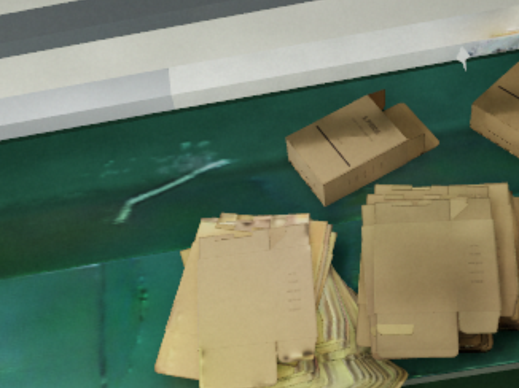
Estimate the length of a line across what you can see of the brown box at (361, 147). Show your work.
True size ≈ 18.6 cm
Endpoints: (341, 108), (378, 178)
Apparent size = √((378 - 341)² + (178 - 108)²) = 79 px
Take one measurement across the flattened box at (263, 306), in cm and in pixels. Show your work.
True size ≈ 24.8 cm
Endpoints: (197, 312), (314, 303)
Apparent size = √((314 - 197)² + (312 - 303)²) = 117 px
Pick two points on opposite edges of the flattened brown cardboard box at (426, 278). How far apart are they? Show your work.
True size ≈ 24.8 cm
Endpoints: (374, 281), (497, 275)
Apparent size = √((497 - 374)² + (281 - 275)²) = 123 px
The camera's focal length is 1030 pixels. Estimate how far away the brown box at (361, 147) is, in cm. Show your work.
Distance = focal length · true size / apparent size = 1030 · 18.6 / 79 = 242.5 cm
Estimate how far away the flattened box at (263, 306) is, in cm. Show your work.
Distance = focal length · true size / apparent size = 1030 · 24.8 / 117 = 218.3 cm
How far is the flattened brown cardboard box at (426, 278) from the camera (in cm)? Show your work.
Distance = focal length · true size / apparent size = 1030 · 24.8 / 123 = 207.7 cm
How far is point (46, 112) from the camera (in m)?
1.967
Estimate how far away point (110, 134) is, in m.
2.598
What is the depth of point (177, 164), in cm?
251.2
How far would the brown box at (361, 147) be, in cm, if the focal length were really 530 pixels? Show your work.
Distance = focal length · true size / apparent size = 530 · 18.6 / 79 = 124.8 cm
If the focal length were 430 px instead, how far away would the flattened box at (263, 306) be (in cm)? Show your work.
Distance = focal length · true size / apparent size = 430 · 24.8 / 117 = 91.1 cm
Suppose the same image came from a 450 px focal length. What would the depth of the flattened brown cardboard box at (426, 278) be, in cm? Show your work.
Distance = focal length · true size / apparent size = 450 · 24.8 / 123 = 90.7 cm
